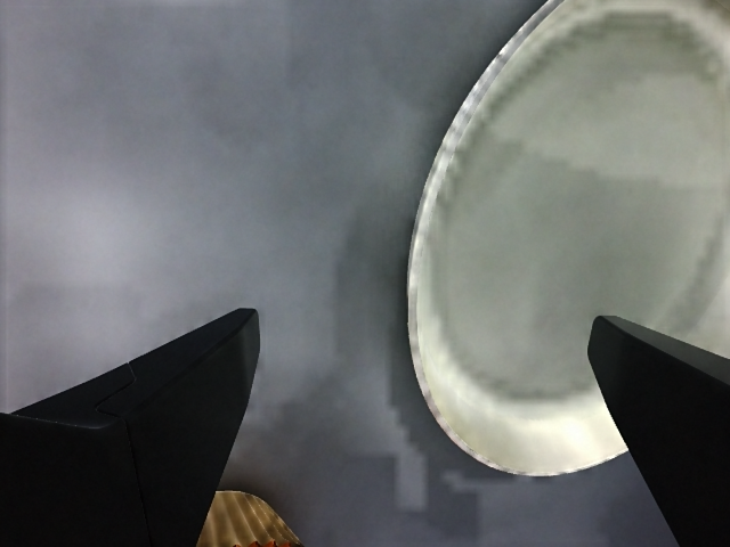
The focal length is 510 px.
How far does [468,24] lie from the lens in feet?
0.501

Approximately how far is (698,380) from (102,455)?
0.084m

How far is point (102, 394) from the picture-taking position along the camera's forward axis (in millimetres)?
67

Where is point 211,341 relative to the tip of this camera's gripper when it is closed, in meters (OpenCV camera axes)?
(-0.040, -0.002, -0.025)

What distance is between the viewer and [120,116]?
12.5 cm

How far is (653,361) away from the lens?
8.9 centimetres

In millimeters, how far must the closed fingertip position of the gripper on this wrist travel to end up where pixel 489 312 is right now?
88

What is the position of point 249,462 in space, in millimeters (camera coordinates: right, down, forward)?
(-41, 66, 179)

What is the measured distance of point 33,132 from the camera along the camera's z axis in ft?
0.389

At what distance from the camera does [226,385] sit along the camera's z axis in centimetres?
9.1

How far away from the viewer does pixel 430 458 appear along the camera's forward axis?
8.54 inches

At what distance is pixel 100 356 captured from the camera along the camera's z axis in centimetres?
14.4

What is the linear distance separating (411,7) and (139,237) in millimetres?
99

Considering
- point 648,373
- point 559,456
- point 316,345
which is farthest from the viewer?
point 559,456

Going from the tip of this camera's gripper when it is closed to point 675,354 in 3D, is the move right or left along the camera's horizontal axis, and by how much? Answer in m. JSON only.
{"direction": "right", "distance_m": 0.039}

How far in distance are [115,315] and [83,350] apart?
0.013 m

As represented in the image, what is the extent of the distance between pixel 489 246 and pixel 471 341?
0.126ft

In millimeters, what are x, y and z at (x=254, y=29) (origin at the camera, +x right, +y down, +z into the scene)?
(-28, -63, 130)

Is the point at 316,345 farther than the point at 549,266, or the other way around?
the point at 549,266

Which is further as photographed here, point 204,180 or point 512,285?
point 512,285

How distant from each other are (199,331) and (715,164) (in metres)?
0.226

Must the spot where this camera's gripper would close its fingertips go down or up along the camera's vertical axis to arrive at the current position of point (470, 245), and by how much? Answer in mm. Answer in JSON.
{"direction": "up", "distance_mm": 24}

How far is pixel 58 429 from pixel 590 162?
0.614 feet

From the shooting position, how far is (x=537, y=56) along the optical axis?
0.161 metres

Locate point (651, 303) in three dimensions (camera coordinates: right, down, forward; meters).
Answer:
(0.133, 0.014, 0.235)

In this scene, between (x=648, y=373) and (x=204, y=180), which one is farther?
(x=204, y=180)

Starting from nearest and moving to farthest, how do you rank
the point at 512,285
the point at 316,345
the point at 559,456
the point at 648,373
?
the point at 648,373 → the point at 316,345 → the point at 512,285 → the point at 559,456
